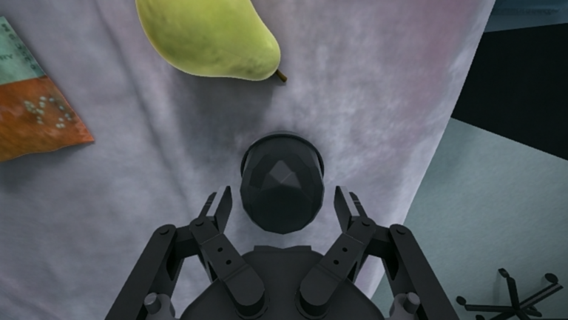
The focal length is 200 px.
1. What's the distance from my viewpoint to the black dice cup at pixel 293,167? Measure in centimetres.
It's 15.1 centimetres away.
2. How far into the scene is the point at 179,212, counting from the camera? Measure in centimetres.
Its depth is about 24.1 centimetres.
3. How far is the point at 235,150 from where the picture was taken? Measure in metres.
The point at 235,150 sits about 0.208 metres away.
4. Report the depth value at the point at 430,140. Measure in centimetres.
Its depth is about 20.2 centimetres.
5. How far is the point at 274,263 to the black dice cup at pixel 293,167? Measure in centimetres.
About 6.8 centimetres, straight-line.
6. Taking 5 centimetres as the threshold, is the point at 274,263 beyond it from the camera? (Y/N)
Y
